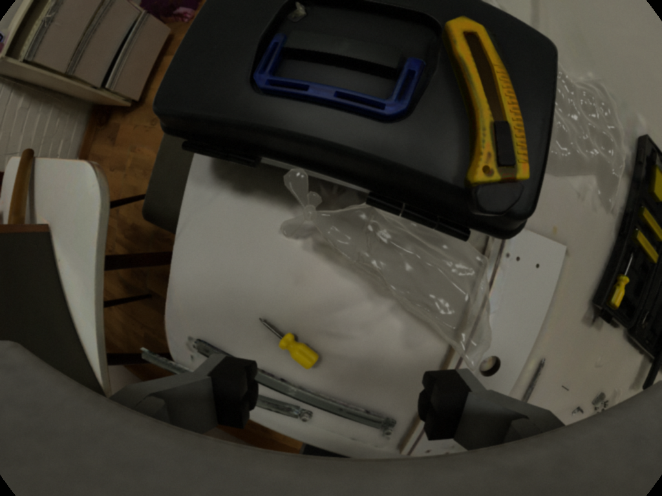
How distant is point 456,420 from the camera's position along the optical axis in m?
0.063

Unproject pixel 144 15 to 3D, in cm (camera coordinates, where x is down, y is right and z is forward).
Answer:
(-110.3, -88.2, 75.7)

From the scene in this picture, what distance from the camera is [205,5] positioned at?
0.182 metres

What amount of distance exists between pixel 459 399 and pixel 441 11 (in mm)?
252

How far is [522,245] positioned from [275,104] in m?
0.295

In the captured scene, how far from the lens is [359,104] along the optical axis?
169 mm

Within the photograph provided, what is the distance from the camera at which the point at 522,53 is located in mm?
143

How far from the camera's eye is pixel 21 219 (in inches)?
10.99

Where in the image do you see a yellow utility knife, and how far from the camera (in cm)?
(505, 158), 13.5 cm

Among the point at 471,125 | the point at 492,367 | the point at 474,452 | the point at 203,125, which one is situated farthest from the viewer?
the point at 492,367

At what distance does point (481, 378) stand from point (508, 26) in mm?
380

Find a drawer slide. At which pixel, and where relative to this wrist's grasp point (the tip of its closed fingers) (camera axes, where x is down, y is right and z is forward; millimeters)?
(355, 412), offset (171, 29, 236)

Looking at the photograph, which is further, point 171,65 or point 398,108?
point 171,65

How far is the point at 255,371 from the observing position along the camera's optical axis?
8.1 centimetres

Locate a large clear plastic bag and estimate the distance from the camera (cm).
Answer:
(399,258), 23.3 cm

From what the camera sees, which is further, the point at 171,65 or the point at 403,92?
the point at 171,65

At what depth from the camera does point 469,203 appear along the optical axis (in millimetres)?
158

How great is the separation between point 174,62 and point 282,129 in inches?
5.82

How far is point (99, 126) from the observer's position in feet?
3.693

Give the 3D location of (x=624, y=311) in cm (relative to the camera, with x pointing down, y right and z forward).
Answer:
(9.8, 45.1, 24.4)
